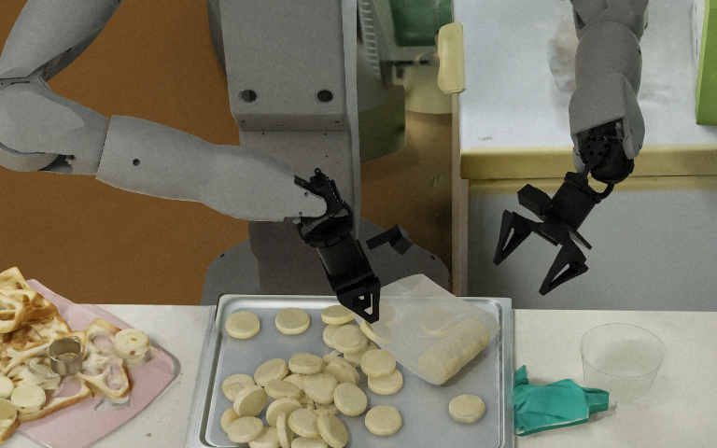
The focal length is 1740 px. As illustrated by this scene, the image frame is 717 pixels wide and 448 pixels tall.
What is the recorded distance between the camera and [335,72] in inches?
105.46

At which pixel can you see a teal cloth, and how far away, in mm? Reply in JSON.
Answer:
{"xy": [556, 396], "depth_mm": 2555}

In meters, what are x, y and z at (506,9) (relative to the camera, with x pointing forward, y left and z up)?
(3.395, -0.289, 0.419)

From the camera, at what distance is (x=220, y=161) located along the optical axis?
248.5 cm

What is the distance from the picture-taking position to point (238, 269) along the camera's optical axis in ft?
11.191

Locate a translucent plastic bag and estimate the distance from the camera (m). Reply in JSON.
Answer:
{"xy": [420, 342], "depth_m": 2.608}

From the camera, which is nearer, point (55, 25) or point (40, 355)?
point (55, 25)

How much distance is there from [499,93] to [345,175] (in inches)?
16.90

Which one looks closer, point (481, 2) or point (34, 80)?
point (34, 80)

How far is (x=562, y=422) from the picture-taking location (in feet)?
8.311

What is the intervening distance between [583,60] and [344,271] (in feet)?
1.667

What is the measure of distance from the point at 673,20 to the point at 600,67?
0.736 meters

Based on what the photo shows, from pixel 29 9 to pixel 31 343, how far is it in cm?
52.5

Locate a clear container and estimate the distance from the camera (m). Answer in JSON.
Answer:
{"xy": [619, 356], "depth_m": 2.645}

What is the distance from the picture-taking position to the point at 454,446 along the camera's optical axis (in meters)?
2.519

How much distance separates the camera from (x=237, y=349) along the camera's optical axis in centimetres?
269.4

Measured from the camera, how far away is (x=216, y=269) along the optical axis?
11.372 ft

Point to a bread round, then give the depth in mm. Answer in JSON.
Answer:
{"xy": [392, 380], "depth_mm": 2611}

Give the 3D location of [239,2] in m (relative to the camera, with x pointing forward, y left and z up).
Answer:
(2.609, 0.179, 0.333)

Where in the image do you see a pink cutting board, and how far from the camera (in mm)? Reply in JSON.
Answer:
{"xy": [79, 431], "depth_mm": 2562}

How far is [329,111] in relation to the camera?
2726 mm

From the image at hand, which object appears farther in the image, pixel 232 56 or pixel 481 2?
pixel 481 2
